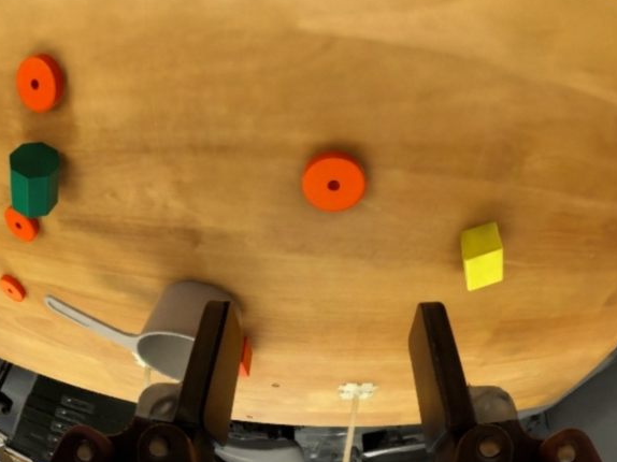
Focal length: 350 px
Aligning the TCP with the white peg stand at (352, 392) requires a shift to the right.
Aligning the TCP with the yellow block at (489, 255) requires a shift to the right.
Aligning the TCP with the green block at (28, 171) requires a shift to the left.
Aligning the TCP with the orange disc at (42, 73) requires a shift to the left.
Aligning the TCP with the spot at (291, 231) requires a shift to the left.
